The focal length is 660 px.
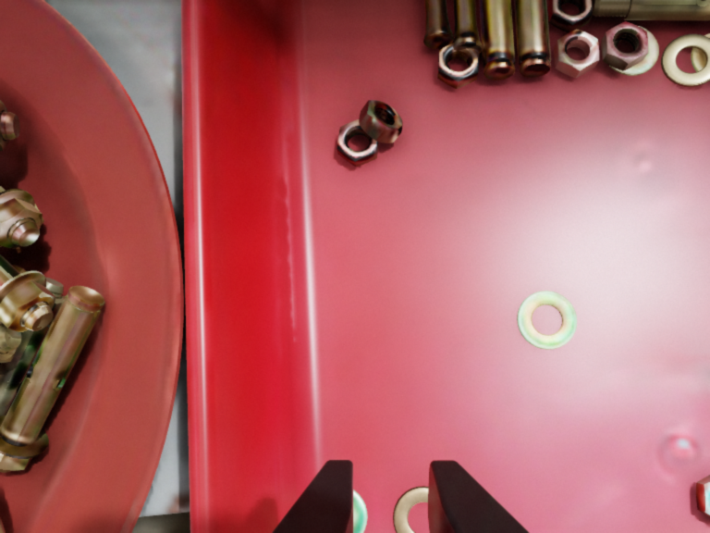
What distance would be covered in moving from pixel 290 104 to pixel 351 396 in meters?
0.089

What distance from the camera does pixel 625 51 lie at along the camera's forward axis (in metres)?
0.200

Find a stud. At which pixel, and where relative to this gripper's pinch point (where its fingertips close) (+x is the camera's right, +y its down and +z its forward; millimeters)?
(464,18), offset (27, -110, 90)

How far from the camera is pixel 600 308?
0.185 m

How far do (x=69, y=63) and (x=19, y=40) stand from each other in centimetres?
1.8

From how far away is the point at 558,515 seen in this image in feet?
0.572

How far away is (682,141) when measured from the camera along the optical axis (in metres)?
0.193

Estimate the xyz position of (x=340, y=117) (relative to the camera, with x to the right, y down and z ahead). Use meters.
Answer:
(-0.004, -0.045, 0.201)

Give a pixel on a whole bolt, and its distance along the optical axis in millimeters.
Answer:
(40, 389), 168 millimeters

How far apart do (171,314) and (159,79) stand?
0.093m

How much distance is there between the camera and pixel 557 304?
0.605 ft

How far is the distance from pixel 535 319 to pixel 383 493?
0.208 ft

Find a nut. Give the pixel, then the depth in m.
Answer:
[467, 77], 0.195 m

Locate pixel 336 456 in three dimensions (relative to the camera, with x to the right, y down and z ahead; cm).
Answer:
(-0.5, 5.2, 18.1)

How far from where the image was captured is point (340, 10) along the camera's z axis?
20.8 centimetres

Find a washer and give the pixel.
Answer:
[404, 526]

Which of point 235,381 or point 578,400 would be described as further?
point 578,400

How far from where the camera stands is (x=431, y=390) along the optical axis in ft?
0.600

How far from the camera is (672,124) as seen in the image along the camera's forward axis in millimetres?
194

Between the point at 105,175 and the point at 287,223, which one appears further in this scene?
the point at 287,223

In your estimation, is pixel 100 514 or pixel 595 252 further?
pixel 595 252
